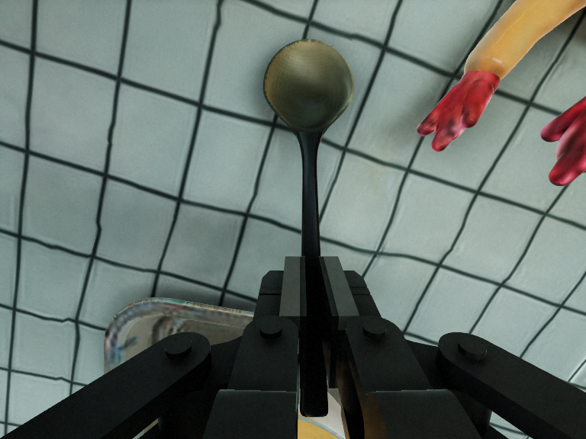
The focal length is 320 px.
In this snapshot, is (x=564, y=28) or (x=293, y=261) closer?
(x=293, y=261)

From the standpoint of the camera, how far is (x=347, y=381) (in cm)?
7.1

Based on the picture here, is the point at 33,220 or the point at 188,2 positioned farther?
the point at 33,220

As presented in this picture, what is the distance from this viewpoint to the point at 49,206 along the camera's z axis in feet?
0.549

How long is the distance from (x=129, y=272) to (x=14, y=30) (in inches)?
4.79

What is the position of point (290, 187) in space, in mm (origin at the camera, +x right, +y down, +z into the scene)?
(-1, -16, 164)

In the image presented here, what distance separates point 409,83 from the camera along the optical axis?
0.148 meters

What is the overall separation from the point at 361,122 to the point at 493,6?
7.1 centimetres

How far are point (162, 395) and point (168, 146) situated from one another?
5.02 inches

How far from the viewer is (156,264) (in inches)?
7.02

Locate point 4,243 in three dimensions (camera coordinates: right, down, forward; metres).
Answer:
(-0.155, 0.013, 0.174)

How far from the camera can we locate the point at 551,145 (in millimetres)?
157

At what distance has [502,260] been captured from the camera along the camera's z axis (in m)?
0.176

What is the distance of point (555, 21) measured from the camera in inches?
4.59

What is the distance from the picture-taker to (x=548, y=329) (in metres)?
0.191

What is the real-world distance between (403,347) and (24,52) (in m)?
0.190

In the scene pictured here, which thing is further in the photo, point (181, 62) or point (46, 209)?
point (46, 209)

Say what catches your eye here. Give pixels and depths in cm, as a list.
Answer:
- dark spoon (302, 96): 13.9 cm
- orange rubber chicken (485, 81): 11.9 cm
